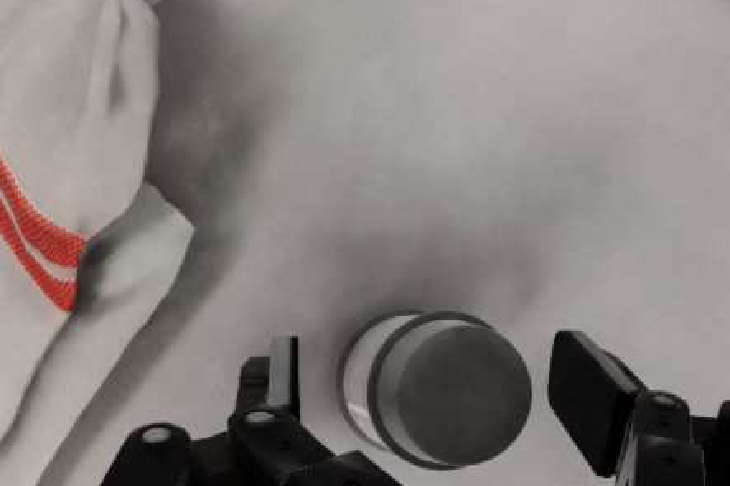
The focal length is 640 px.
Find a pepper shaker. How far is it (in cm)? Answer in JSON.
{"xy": [411, 376], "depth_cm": 12.6}
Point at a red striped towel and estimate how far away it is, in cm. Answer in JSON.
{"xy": [15, 236], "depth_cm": 16.4}
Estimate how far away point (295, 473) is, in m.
0.092
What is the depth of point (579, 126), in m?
0.202
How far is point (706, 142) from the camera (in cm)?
20.2
